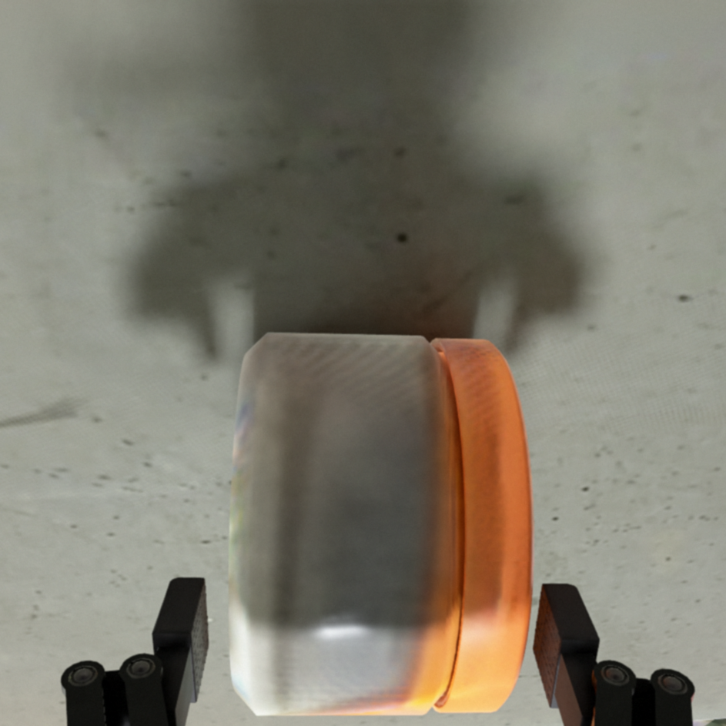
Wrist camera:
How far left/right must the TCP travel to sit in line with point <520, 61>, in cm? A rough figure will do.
3 cm to the right
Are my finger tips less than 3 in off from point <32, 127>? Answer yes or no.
no
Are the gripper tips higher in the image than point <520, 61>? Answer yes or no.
no
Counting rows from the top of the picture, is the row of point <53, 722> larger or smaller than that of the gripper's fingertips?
larger
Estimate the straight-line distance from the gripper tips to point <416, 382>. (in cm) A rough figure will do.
~5 cm
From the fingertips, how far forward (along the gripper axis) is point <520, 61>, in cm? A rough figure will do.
~5 cm
